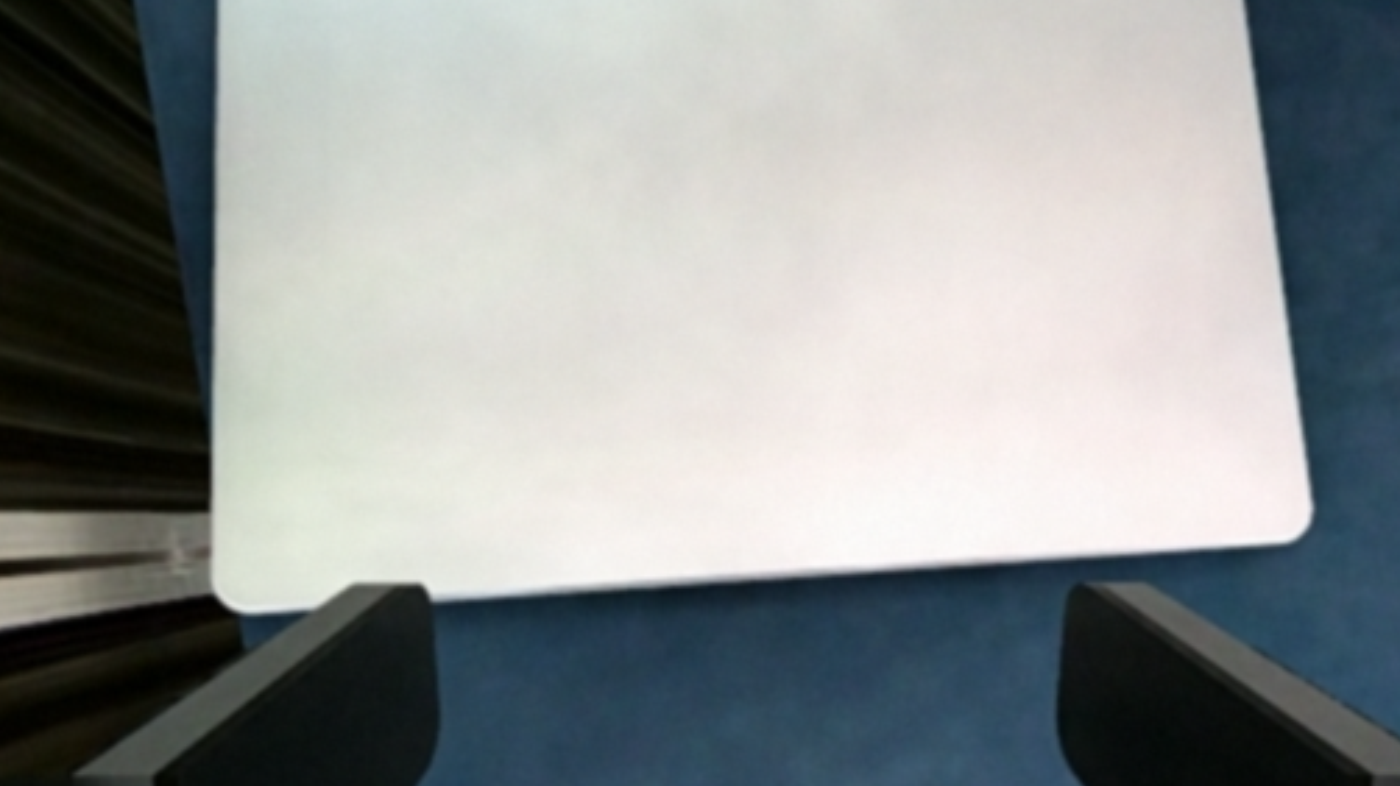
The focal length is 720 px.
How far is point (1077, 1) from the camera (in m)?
0.212
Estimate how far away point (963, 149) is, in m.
0.204
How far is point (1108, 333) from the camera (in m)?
0.202
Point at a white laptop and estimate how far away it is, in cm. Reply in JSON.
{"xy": [561, 110], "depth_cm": 19.7}
